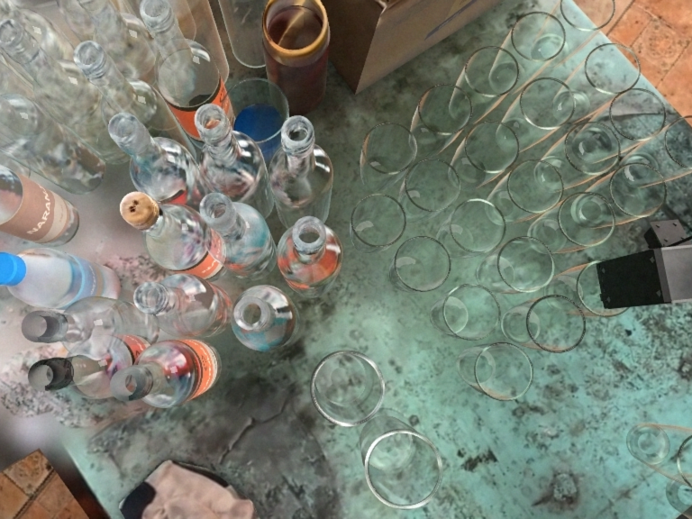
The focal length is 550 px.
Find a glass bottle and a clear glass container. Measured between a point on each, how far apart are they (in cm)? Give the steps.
Glass bottle: at (279, 322), depth ≈ 51.4 cm
Clear glass container: at (631, 203), depth ≈ 64.9 cm
Offset in the image plane ≈ 43.5 cm
Depth offset = 64.9 - 51.4 = 13.5 cm
Total distance = sqrt(offset in the image plane^2 + depth offset^2) = sqrt(43.5^2 + 13.5^2) = 45.5 cm
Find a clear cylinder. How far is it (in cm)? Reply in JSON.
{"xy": [662, 444], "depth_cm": 58.0}
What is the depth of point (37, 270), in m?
0.522
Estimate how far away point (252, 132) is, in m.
0.648
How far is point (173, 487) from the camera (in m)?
0.663
